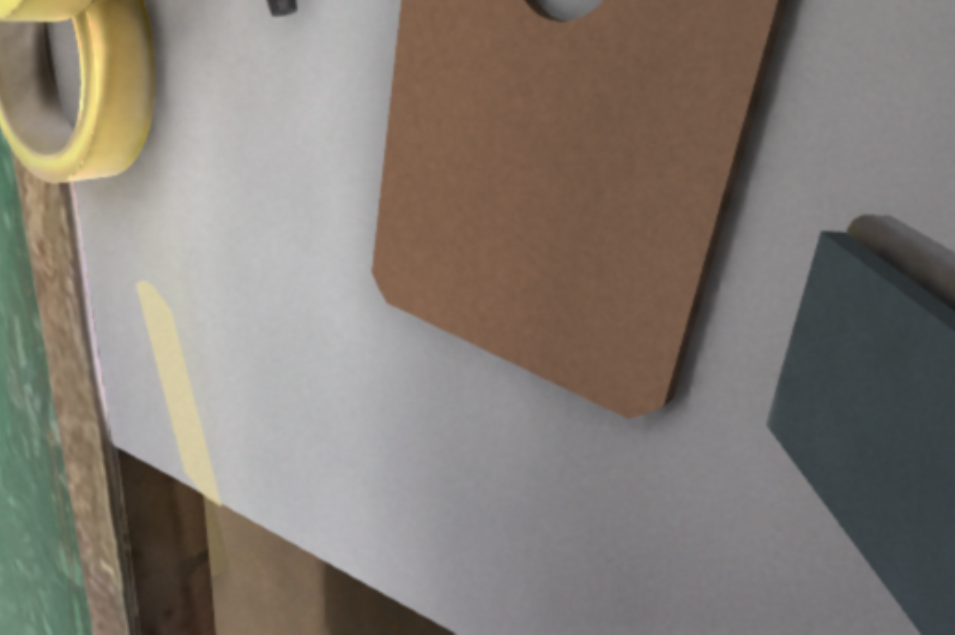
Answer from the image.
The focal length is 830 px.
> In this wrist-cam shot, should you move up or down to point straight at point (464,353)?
down
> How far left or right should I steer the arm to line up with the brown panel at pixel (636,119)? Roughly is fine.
right: 2 inches
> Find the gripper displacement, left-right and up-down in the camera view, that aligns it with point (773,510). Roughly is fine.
right: 3 inches and down: 3 inches
